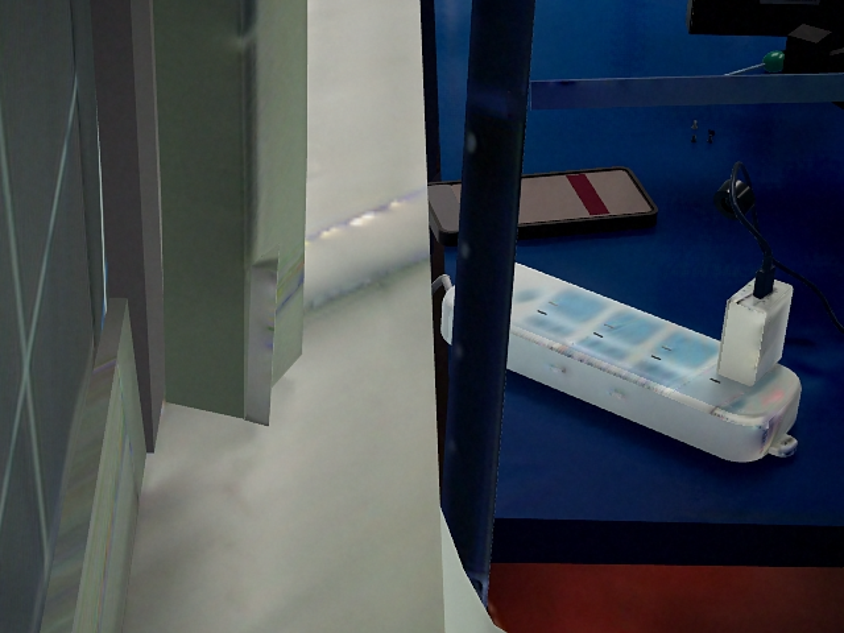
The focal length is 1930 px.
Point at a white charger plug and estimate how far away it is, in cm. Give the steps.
Position in the image: (741, 326)
Edges: (744, 383), (766, 256)
Size in pixels = √((766 − 744)² + (383 − 256)²) = 129 px
Actual size ≈ 8.2 cm
Distance from the camera = focal length × actual size / size in pixels = 1930 × 8.2 / 129 = 122.7 cm
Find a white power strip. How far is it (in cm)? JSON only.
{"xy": [617, 380], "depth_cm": 120.2}
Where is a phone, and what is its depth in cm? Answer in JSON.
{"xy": [615, 190], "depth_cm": 144.2}
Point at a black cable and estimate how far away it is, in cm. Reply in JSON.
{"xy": [735, 205], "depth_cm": 116.8}
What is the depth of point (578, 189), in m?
1.441
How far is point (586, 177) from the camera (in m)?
1.457
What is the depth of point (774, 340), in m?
1.195
